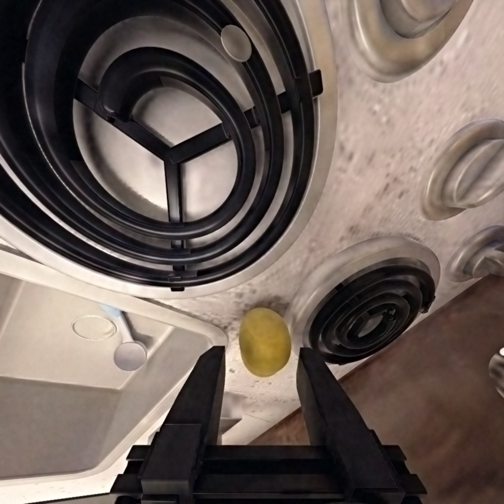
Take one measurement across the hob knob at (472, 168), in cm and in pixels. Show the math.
Actual size ~ 3.3 cm
Endpoints: (472, 146), (472, 208)
Size in the image = 208 - 146 = 62 px
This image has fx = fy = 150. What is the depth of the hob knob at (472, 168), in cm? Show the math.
Distance from the camera = focal length * actual size / size in the image = 150 * 3.3 / 62 = 8.0 cm
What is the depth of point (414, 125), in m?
0.08
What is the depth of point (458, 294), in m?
0.16
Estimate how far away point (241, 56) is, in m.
0.04
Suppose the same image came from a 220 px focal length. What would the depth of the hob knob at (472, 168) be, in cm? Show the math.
Distance from the camera = focal length * actual size / size in the image = 220 * 3.3 / 62 = 11.7 cm
